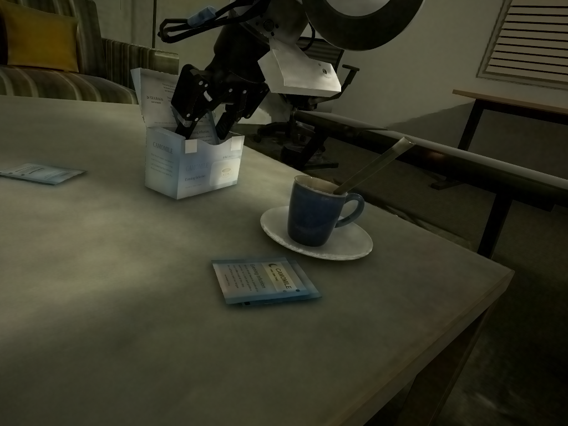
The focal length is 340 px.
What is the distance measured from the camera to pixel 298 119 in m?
1.82

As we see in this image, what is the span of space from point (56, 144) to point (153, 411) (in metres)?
0.56

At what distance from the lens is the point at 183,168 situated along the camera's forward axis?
1.494 feet

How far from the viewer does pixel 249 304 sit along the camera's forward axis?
0.947 feet

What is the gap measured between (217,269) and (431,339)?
20.0 centimetres

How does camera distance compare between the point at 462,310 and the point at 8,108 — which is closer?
the point at 462,310

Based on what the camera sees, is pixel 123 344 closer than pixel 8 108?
Yes

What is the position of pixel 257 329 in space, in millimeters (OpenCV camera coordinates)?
(-21, 91, 268)

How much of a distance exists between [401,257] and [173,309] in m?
0.28

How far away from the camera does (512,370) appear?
3.129ft

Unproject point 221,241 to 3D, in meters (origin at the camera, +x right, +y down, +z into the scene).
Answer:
(-0.070, 0.032, 0.385)

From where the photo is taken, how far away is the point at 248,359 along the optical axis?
0.786ft

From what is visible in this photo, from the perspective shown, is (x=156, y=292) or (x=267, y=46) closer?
(x=156, y=292)

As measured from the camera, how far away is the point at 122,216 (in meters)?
0.40

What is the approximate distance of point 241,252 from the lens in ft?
1.22

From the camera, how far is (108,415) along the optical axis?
0.615 ft

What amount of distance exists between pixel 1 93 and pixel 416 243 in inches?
54.50
